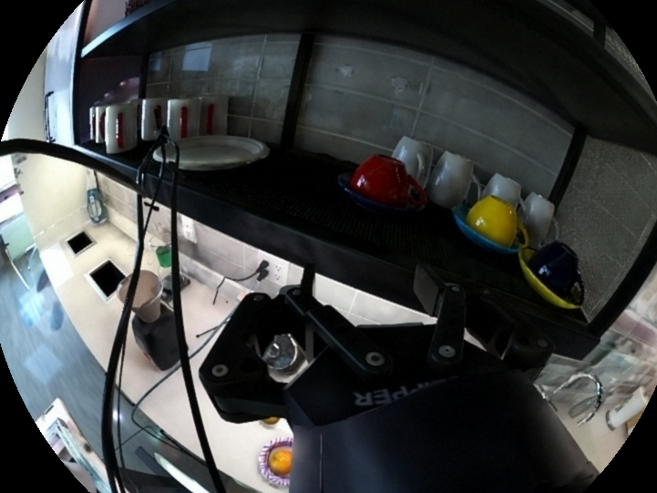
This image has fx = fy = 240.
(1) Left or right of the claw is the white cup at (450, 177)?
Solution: For the white cup at (450, 177), it's right.
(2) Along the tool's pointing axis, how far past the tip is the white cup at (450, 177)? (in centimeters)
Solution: Around 25.2 cm to go.
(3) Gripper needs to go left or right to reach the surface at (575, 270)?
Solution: Pretty sure it's right.
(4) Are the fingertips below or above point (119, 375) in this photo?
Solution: The fingertips appear above point (119, 375) in the photo.
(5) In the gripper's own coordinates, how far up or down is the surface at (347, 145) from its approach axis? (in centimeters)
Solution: Shift 12.0 cm up.
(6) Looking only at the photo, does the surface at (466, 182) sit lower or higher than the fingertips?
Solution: In the photo, the surface at (466, 182) appears higher than the fingertips.
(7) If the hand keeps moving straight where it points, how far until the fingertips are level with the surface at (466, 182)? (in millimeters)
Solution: 248 mm from the fingertips.
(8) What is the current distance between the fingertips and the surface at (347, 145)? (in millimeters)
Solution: It's 423 mm.
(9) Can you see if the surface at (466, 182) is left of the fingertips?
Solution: No
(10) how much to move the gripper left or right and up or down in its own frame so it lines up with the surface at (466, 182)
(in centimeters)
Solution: It's 23.3 cm right and 5.5 cm up in the gripper's frame.
